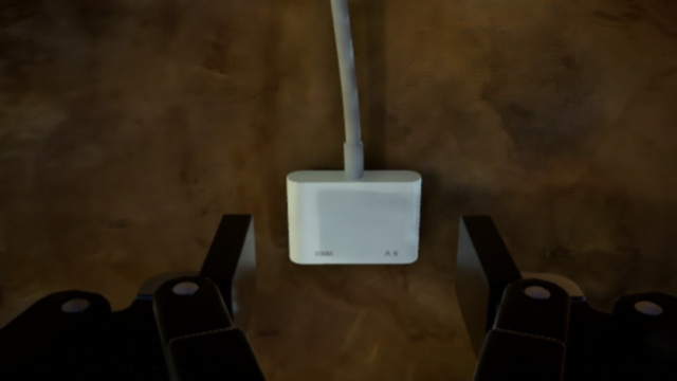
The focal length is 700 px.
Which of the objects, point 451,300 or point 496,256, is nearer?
point 496,256

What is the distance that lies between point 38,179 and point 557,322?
0.141 meters

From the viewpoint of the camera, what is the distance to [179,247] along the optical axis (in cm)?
20.7

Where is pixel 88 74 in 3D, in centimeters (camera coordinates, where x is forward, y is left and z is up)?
(18.3, 6.5, 3.0)

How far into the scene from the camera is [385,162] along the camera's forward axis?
203 millimetres

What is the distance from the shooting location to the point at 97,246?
0.656 feet

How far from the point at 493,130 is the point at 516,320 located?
87mm

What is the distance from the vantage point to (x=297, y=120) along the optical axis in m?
0.200

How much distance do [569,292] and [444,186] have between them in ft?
0.234

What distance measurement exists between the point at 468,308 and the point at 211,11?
0.102 metres

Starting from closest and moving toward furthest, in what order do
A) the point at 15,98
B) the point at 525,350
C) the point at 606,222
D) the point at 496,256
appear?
the point at 525,350 → the point at 496,256 → the point at 15,98 → the point at 606,222

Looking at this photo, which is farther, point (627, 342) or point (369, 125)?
point (369, 125)

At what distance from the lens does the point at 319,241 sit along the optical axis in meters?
0.201

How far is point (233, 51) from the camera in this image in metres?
0.193

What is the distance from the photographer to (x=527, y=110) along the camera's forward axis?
0.192 meters

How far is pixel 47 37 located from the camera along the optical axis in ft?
0.566

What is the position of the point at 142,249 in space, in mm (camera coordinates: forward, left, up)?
(204, 57, -17)
